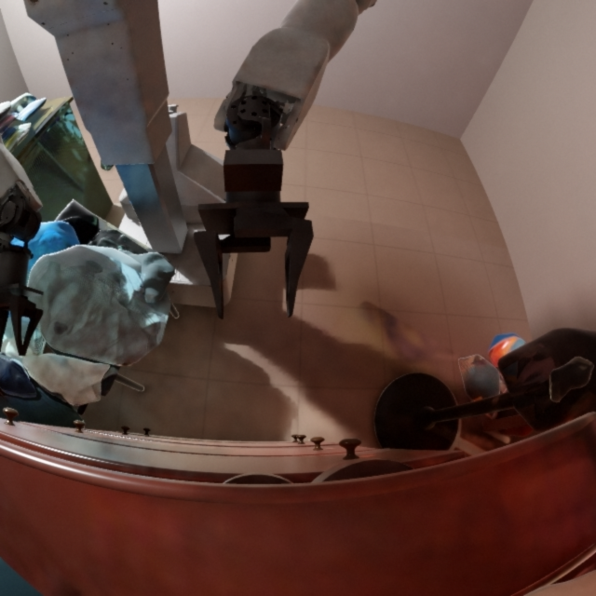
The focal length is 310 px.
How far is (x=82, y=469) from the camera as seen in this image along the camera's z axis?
0.10m

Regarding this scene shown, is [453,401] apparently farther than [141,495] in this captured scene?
Yes

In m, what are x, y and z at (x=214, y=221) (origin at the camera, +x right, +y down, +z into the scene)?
(-0.082, -0.076, 0.288)

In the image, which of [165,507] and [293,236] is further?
[293,236]

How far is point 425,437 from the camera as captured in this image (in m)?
1.06

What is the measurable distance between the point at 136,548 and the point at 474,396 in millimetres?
1364

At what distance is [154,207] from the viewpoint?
0.84 m

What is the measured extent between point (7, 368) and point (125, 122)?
0.68m

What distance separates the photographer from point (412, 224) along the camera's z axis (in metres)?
1.61

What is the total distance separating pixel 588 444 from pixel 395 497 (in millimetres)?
158

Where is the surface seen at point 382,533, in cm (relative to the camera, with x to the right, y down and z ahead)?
(3.7, 10.3, 10.3)

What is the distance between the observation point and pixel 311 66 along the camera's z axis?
28.8cm

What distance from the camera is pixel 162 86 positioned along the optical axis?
1.861ft

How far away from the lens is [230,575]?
8.9 cm

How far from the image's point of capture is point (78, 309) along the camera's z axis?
2.010 feet

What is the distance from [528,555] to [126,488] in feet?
0.71

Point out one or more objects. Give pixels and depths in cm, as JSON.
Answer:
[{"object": "crumpled cloth", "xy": [151, 273], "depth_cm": 76.6}]

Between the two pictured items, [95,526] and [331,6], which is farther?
[331,6]
